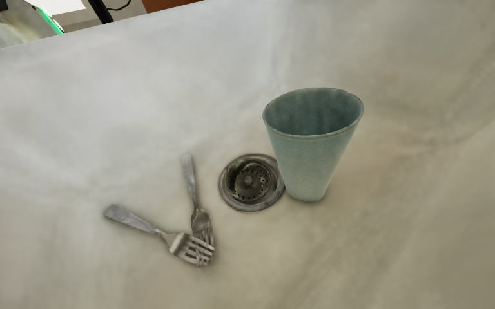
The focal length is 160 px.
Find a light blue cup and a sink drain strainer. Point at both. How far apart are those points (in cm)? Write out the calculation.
Light blue cup: pixel (308, 156), depth ≈ 14.3 cm
Sink drain strainer: pixel (259, 182), depth ≈ 28.4 cm
Offset in the image plane ≈ 5.8 cm
Depth offset = 28.4 - 14.3 = 14.1 cm
Total distance = sqrt(offset in the image plane^2 + depth offset^2) = sqrt(5.8^2 + 14.1^2) = 15.2 cm
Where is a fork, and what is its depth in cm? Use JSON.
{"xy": [176, 240], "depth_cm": 20.7}
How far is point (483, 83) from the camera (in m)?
0.184
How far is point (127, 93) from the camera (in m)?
0.257
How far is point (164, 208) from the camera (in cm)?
24.8
